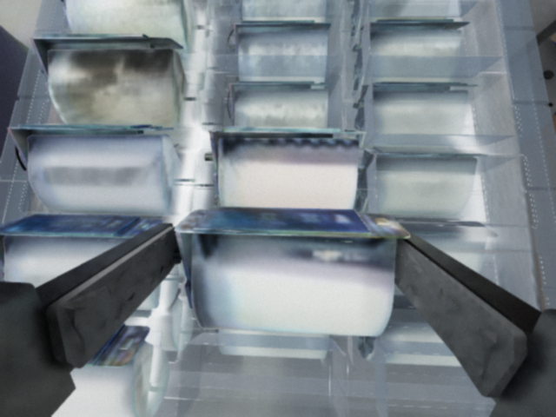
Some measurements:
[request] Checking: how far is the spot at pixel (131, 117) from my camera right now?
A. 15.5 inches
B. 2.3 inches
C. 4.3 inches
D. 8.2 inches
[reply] C
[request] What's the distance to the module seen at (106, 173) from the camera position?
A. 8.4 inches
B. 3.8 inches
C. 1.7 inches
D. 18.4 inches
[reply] B
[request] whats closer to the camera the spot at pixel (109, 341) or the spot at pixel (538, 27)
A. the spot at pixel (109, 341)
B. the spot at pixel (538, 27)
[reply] A
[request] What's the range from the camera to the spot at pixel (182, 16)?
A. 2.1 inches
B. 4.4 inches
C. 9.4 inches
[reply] B
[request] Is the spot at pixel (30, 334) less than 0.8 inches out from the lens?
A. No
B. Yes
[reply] A
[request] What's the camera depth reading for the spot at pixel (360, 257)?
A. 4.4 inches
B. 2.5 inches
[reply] B
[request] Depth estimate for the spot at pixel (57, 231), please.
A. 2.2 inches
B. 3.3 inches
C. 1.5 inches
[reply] B
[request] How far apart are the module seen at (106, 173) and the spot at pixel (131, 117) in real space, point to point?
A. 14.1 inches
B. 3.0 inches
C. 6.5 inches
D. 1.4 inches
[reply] D
